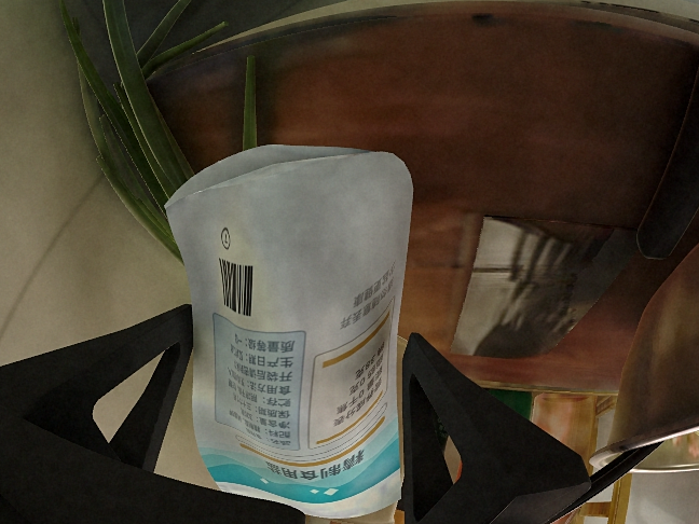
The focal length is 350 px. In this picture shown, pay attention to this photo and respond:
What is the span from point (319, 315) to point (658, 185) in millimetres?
148

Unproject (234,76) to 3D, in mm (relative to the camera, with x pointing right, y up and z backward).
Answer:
(-47, 79, -128)

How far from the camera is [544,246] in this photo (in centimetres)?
15.9

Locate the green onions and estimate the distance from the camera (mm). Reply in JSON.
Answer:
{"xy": [146, 127], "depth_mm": 145}

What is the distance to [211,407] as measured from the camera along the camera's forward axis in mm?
123

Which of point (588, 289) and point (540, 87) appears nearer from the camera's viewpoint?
point (540, 87)

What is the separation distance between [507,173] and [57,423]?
16.7 centimetres

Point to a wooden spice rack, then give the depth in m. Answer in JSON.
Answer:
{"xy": [622, 494], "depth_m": 0.226}

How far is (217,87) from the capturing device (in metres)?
0.14

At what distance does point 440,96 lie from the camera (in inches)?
4.58

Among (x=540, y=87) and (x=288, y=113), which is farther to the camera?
(x=288, y=113)

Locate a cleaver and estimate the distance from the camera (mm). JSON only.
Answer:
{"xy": [561, 272], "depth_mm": 170}

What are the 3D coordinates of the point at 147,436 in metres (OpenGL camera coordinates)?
(-0.062, -0.054, -0.086)

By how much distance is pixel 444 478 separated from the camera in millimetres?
90

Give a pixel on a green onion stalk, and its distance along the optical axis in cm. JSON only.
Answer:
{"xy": [248, 128], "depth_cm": 14.0}

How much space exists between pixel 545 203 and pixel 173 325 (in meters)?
0.16

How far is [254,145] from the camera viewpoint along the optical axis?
149 millimetres

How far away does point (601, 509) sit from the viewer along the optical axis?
0.831ft

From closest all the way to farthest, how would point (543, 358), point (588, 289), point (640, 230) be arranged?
point (640, 230) < point (588, 289) < point (543, 358)

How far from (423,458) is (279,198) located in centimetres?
8.5

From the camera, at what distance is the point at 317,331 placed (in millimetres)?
89
